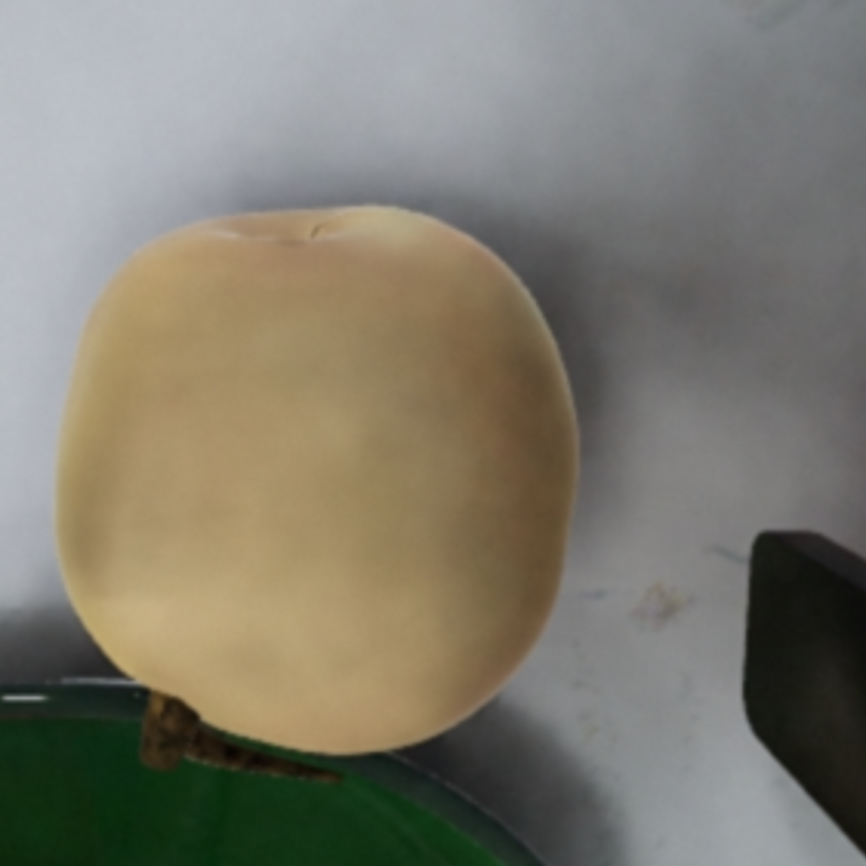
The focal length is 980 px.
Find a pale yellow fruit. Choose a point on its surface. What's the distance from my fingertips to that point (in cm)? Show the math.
Where the fingertips would meet: pixel (343, 579), depth ≈ 11.6 cm
Pale yellow fruit: pixel (331, 371), depth ≈ 12.0 cm
Ahead = object depth - fingertip depth = 12.0 - 11.6 = 0.4 cm
Right of the fingertips ≈ -0.1 cm
Down from the fingertips ≈ -2.5 cm
Distance = √(ahead² + right² + down²) = √(0.4² + (-0.1)² + (-2.5)²) = 2.5 cm
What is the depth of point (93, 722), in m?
0.210
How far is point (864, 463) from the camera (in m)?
0.186
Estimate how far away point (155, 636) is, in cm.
12.8
